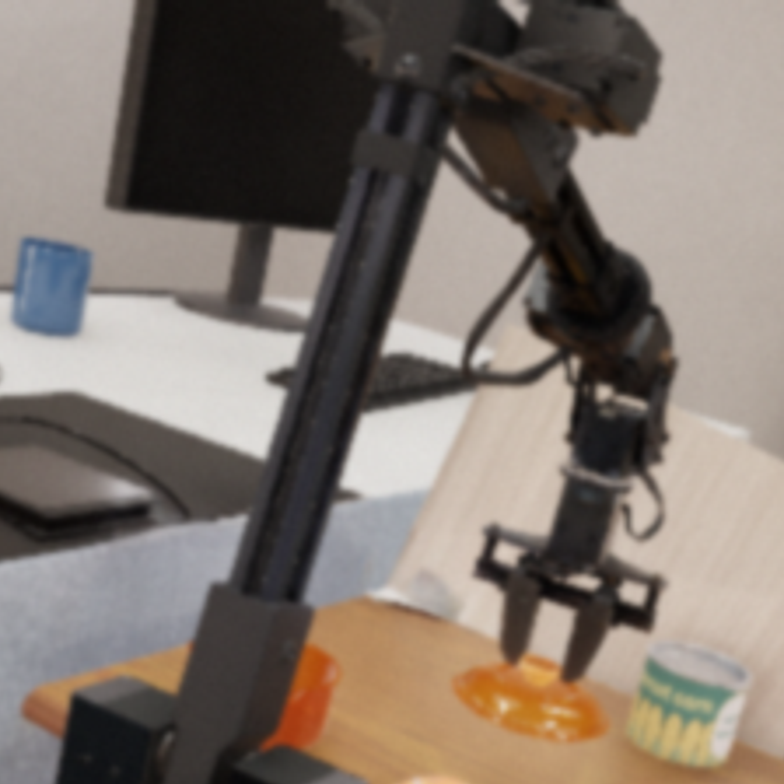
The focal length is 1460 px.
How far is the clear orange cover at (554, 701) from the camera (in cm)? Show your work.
Actual span ≈ 8.6 cm
Edge pixels: (455, 676), (608, 715)
Apparent span = √((608 - 455)² + (715 - 676)²) = 158 px
Depth = focal length × actual span / apparent span = 1460 × 8.6 / 158 = 79.5 cm
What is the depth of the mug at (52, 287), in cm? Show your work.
Actual span ≈ 7.8 cm
Edge pixels: (14, 282), (86, 293)
Apparent span = √((86 - 14)² + (293 - 282)²) = 73 px
Depth = focal length × actual span / apparent span = 1460 × 7.8 / 73 = 156.0 cm
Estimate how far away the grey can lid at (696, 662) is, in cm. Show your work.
Actual span ≈ 6.9 cm
Edge pixels: (647, 647), (752, 681)
Apparent span = √((752 - 647)² + (681 - 647)²) = 110 px
Depth = focal length × actual span / apparent span = 1460 × 6.9 / 110 = 91.6 cm
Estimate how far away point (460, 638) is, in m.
1.020
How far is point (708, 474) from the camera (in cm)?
93.9
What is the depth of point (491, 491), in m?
1.023
